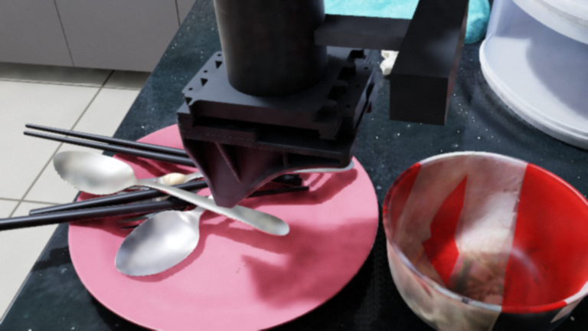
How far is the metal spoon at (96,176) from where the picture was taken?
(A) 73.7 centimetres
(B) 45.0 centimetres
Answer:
(B) 45.0 centimetres
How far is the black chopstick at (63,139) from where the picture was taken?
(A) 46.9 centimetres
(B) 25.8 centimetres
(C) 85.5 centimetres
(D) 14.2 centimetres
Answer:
(A) 46.9 centimetres
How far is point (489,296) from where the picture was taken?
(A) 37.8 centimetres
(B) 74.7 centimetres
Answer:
(A) 37.8 centimetres
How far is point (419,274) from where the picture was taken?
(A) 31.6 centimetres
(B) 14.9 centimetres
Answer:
(A) 31.6 centimetres
